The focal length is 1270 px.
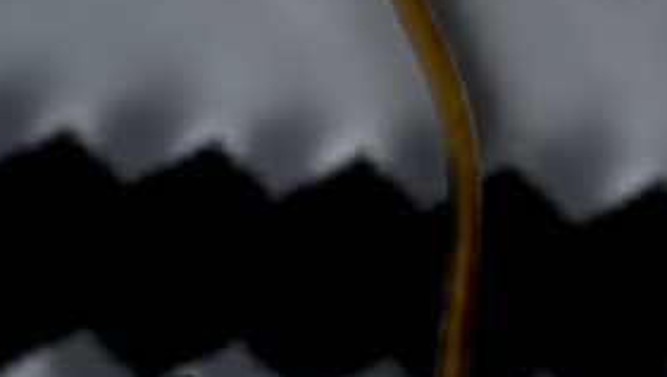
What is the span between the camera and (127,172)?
0.529 ft

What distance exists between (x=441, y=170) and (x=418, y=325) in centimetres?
2.0

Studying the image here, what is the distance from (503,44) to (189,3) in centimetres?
4.1

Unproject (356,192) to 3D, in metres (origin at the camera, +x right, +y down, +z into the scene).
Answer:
(0.003, 0.000, 0.159)

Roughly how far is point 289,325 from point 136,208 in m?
0.024

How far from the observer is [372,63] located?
0.531 feet

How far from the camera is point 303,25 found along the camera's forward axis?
163 mm

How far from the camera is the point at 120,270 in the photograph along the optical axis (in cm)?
15.9

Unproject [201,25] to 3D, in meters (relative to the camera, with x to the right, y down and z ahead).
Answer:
(-0.017, -0.021, 0.164)

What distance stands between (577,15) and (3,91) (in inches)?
2.91

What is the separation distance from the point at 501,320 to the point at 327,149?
3.0 centimetres

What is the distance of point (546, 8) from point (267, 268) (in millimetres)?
49

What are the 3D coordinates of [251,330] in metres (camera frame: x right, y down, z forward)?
(-0.010, 0.017, 0.157)

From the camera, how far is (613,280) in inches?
6.11

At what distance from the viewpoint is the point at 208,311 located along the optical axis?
0.517ft

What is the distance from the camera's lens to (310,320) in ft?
0.514

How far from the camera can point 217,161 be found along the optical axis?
16.1 centimetres

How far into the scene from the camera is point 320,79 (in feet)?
0.531
